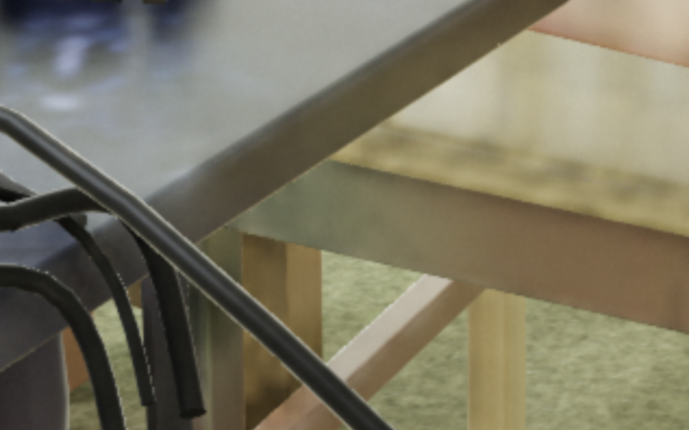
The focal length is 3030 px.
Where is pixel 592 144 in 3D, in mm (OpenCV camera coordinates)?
(112, -32, 1366)

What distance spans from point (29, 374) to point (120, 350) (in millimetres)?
1218

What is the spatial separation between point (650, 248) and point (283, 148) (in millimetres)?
670

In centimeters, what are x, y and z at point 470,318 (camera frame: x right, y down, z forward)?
(7.9, 6.5, 190.6)

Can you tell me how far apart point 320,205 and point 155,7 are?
0.673 m

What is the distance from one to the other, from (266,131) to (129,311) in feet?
0.260

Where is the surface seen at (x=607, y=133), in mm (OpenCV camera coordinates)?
(120, -37, 1377)

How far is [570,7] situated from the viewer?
92.9 centimetres

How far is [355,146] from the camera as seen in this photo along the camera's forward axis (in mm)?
1393

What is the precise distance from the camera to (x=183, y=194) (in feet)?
2.221

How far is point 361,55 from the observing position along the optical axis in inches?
29.09

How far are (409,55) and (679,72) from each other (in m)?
0.705

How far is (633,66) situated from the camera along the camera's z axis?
1447 mm

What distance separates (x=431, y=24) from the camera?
0.757 m

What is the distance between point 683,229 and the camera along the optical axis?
132.8cm

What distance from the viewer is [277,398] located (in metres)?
1.770

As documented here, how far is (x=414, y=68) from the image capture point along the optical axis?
2.471 feet
